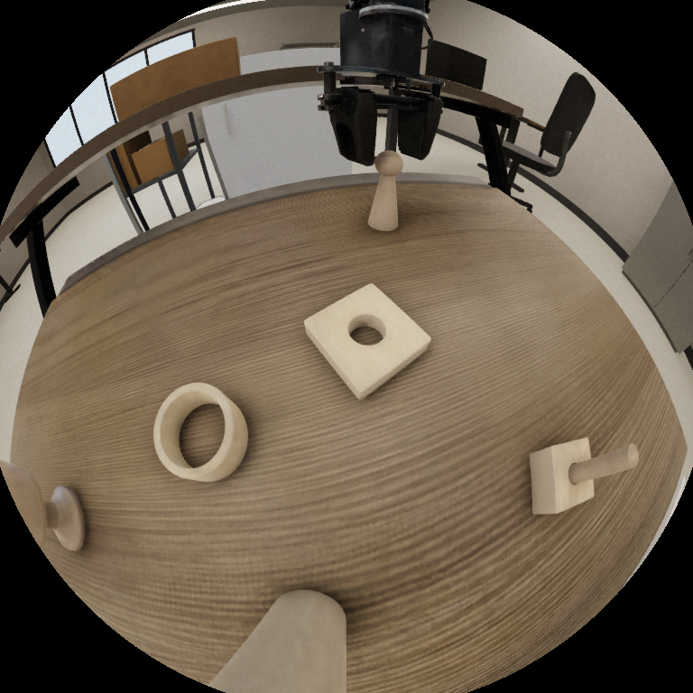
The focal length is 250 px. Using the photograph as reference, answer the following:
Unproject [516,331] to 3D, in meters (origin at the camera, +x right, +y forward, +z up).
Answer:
(0.103, 0.130, 0.009)

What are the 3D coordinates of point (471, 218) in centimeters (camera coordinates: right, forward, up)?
(12.0, 20.1, 12.3)

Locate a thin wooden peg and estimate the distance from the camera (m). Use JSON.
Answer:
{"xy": [581, 468], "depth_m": 0.062}

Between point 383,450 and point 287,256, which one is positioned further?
point 287,256

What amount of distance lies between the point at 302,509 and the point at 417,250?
17.0 cm

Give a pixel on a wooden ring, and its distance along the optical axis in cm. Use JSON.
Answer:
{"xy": [178, 403], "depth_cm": 9.3}

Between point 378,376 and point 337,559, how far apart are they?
0.077 metres

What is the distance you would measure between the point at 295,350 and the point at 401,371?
0.172 ft

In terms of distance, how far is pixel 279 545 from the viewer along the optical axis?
75 millimetres

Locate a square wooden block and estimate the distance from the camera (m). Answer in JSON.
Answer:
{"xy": [334, 322], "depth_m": 0.117}

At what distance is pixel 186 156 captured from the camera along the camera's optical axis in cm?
86.1

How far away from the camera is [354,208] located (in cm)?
20.0

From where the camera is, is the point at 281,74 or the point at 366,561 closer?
the point at 366,561

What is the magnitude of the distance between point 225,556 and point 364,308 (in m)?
0.131

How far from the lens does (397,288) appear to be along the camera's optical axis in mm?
146

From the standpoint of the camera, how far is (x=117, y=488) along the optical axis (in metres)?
0.077

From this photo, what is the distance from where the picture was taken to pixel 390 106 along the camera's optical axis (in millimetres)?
103

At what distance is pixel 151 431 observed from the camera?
0.096m

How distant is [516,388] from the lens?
0.361 ft

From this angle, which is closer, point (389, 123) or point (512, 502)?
point (512, 502)
